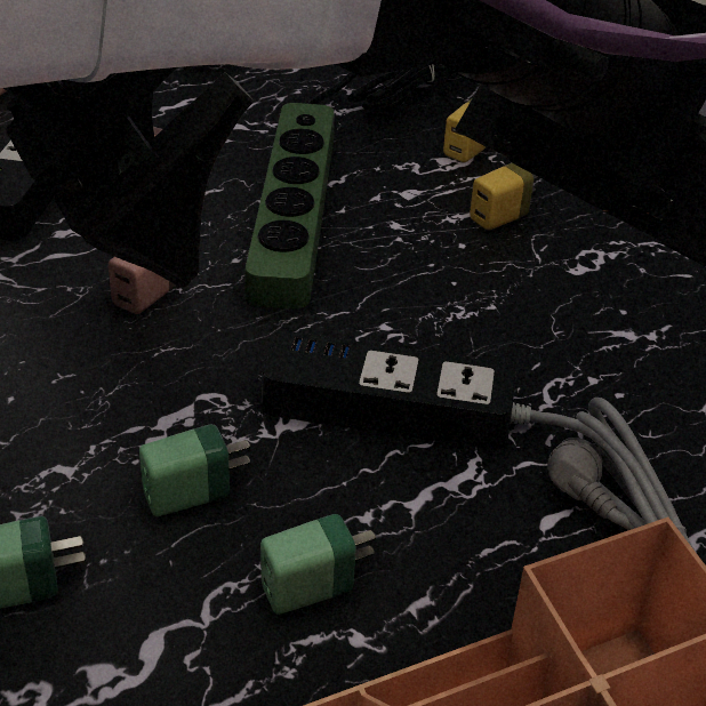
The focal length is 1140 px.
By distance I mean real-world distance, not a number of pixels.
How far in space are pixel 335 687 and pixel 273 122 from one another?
56.0cm

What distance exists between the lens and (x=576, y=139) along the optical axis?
43.3 centimetres

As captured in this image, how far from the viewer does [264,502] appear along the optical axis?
0.681 meters

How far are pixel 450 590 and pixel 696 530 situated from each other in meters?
0.156

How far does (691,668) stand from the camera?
1.717 ft

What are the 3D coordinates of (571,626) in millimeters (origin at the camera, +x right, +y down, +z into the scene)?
(112, 138, 586)

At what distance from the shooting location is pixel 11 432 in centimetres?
71.7

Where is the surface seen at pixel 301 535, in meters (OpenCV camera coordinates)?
(-0.026, 0.094, 0.610)

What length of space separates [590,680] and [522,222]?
1.581 feet

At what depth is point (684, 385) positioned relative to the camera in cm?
76.8

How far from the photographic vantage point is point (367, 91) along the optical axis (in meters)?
1.029

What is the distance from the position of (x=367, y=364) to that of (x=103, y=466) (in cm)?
17.0

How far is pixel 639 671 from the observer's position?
50.3 cm

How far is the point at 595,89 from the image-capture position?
37.4cm
